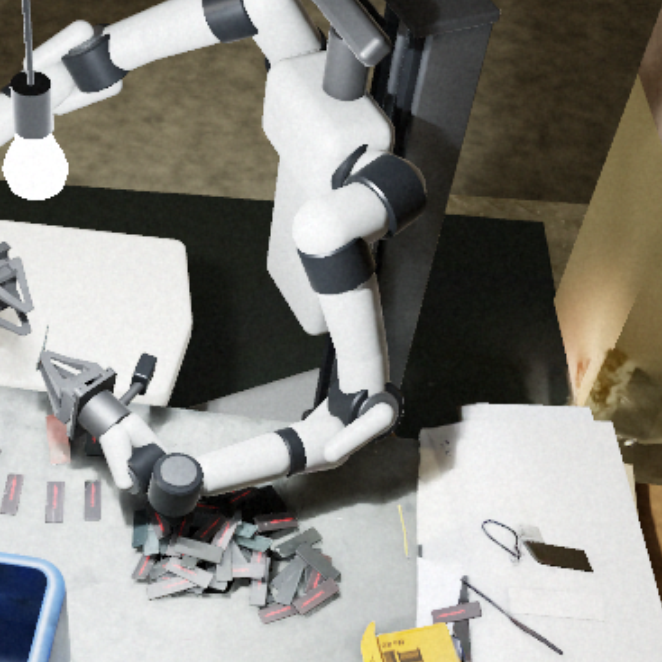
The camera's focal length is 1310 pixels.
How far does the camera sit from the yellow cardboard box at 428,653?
1.64 m
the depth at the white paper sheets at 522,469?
1.85 m
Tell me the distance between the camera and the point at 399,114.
1.77 m
